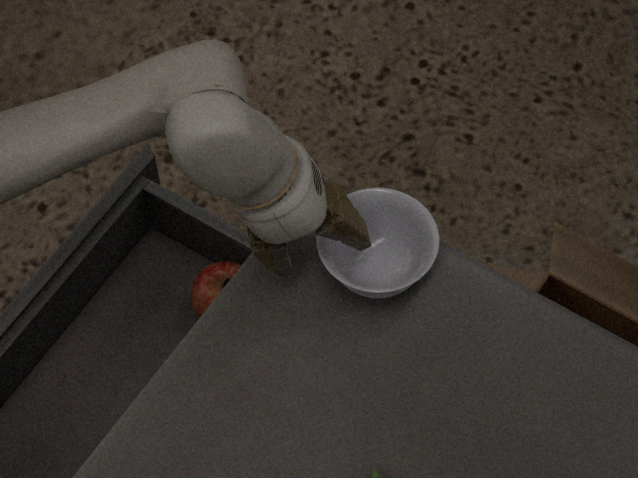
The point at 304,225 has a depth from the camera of 4.9 feet.
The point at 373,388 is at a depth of 5.2 feet.
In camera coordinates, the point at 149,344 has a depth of 6.2 feet.
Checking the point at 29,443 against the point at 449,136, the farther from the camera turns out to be the point at 449,136.
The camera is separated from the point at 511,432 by 5.1 feet.
